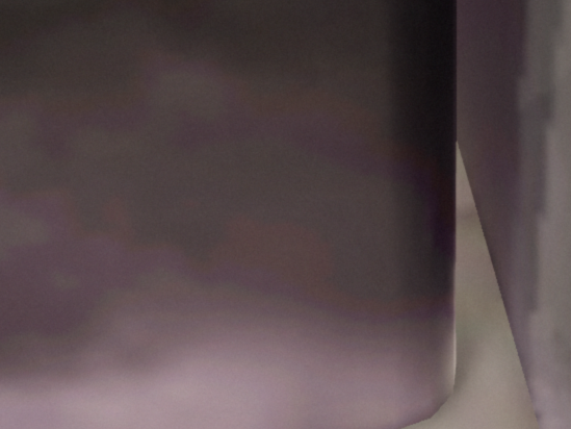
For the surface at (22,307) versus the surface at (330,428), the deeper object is the surface at (330,428).
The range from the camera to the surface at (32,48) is 16 cm.
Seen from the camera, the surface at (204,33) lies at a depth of 16 cm.
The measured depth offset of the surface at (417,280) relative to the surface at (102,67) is 4 cm.
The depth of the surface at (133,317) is 20 cm.
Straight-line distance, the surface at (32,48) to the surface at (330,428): 10 cm.
